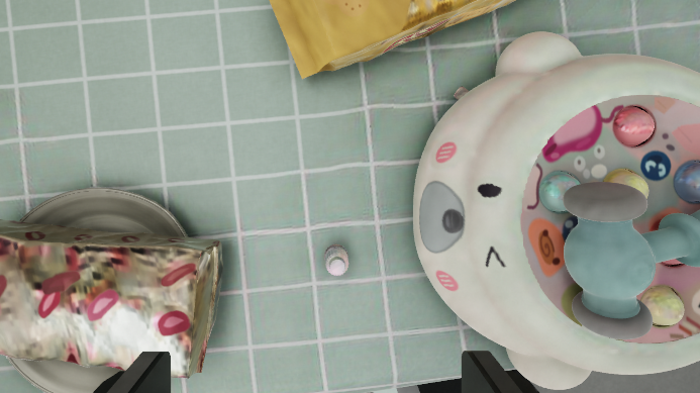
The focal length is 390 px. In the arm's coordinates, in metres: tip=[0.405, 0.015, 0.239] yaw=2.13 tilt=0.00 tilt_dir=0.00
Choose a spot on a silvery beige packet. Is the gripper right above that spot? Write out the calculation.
Silvery beige packet: at (57, 291)
Where the gripper would land: (320, 244)
Error right in the image ≈ -0.150 m
Error up in the image ≈ -0.016 m
Image right, in the arm's axes = (cos(yaw), sin(yaw)) = (cos(2.13), sin(2.13)) = (-0.531, 0.848)
Image up, in the arm's axes = (-sin(yaw), cos(yaw)) = (-0.848, -0.531)
Move = error right * image right + error up * image up = -0.150 * (-0.531, 0.848) + (-0.016) * (-0.848, -0.531) = (0.093, -0.119) m
Goal = tip + move = (0.405, 0.015) + (0.093, -0.119) = (0.498, -0.104) m
Length of the move = sqrt(0.093^2 + (-0.119)^2) = 0.151 m
Lined up (within 0.02 m)? 0.151 >= 0.02, so no
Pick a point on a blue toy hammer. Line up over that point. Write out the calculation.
Blue toy hammer: at (617, 270)
Where the gripper would land: (320, 244)
Error right in the image ≈ 0.137 m
Error up in the image ≈ 0.012 m (measured in the arm's xy plane; from this camera angle, the point appears below the landing spot)
Image right, in the arm's axes = (cos(yaw), sin(yaw)) = (cos(2.13), sin(2.13)) = (-0.531, 0.848)
Image up, in the arm's axes = (-sin(yaw), cos(yaw)) = (-0.848, -0.531)
Move = error right * image right + error up * image up = 0.137 * (-0.531, 0.848) + 0.012 * (-0.848, -0.531) = (-0.083, 0.110) m
Goal = tip + move = (0.405, 0.015) + (-0.083, 0.110) = (0.322, 0.125) m
Length of the move = sqrt((-0.083)^2 + 0.110^2) = 0.138 m
Lined up before moving (within 0.02 m)? 0.138 >= 0.02, so no
